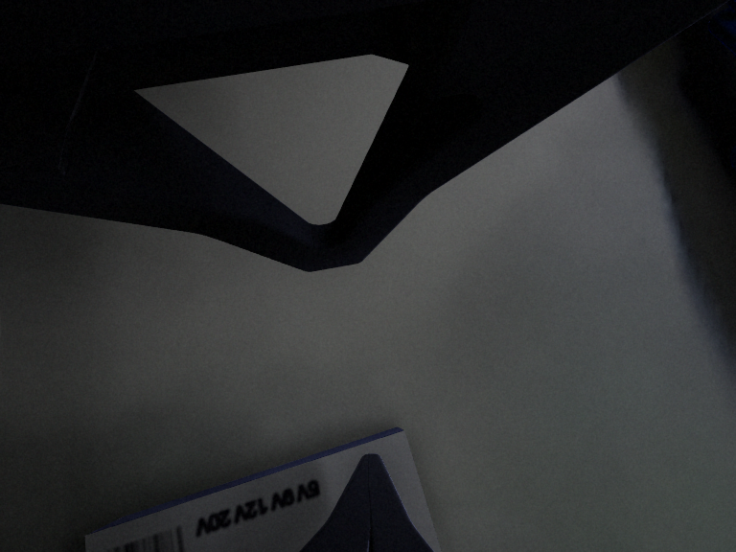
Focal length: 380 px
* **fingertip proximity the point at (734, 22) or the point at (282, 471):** the point at (282, 471)
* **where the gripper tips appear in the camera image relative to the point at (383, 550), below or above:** above
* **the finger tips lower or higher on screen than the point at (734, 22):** lower
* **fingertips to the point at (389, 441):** 2.1 cm
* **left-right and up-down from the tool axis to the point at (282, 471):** left 2.8 cm and down 1.1 cm
